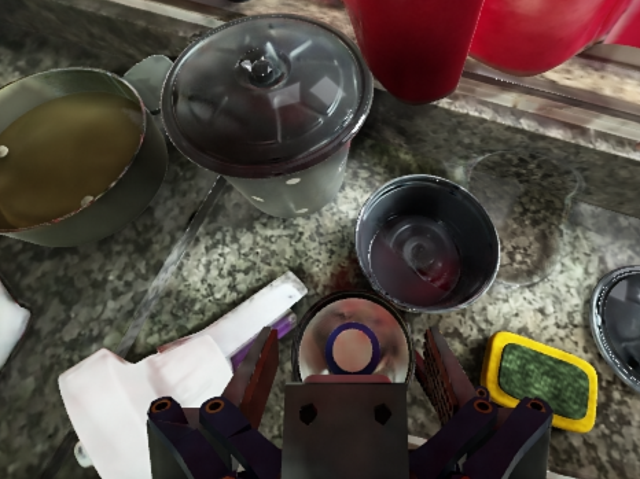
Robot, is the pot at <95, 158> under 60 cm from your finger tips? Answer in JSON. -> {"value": true}
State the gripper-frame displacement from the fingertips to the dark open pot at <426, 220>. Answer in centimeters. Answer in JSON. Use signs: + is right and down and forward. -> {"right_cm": 8.7, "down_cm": -0.5, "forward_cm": 23.7}
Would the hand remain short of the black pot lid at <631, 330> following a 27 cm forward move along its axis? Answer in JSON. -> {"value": false}
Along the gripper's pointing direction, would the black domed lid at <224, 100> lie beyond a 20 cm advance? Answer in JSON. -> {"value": false}
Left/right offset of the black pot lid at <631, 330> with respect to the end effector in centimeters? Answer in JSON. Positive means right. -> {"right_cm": 27.8}
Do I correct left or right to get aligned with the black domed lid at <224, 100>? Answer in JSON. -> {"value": "left"}
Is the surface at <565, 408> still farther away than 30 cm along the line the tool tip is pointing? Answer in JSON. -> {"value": false}
